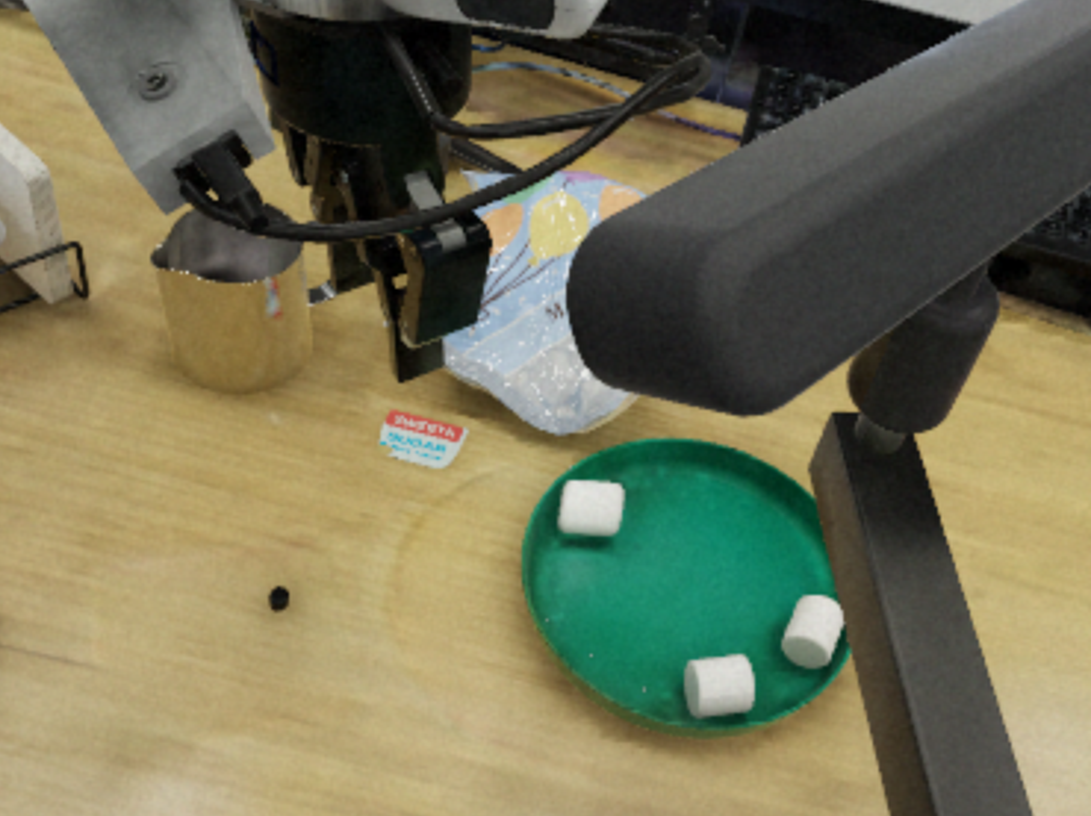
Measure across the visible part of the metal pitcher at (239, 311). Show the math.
True span ≈ 8.9 cm
Opposite edges: (156, 286), (311, 333)
Span in pixels = √((311 - 156)² + (333 - 286)²) = 162 px
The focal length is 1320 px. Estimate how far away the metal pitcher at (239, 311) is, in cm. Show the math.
Distance from the camera = focal length · true span / span in pixels = 1320 · 8.9 / 162 = 72.5 cm
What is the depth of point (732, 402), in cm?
19.2
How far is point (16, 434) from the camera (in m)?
0.697
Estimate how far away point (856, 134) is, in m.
0.220
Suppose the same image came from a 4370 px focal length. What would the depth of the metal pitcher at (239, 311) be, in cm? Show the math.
Distance from the camera = focal length · true span / span in pixels = 4370 · 8.9 / 162 = 240.1 cm
